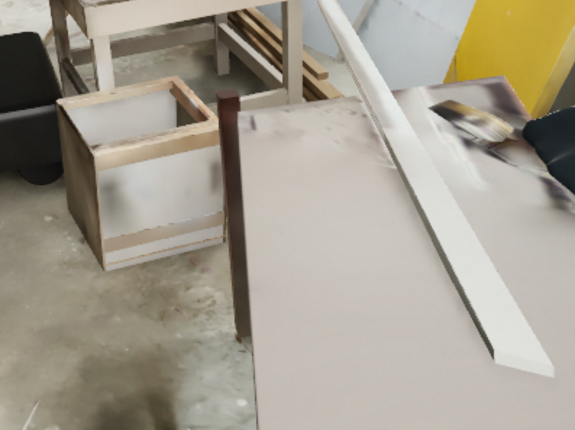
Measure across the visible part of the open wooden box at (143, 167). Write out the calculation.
True span ≈ 42.7 cm
Edges: (127, 85), (162, 257)
Apparent span = √((162 − 127)² + (257 − 85)²) = 176 px
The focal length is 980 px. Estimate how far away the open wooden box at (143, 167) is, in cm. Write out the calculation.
Depth = focal length × true span ÷ apparent span = 980 × 42.7 ÷ 176 = 237.8 cm
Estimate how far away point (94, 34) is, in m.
2.349
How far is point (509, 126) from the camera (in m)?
1.558
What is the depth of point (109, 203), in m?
2.190
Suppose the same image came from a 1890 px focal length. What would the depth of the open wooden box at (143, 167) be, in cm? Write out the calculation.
Depth = focal length × true span ÷ apparent span = 1890 × 42.7 ÷ 176 = 458.5 cm
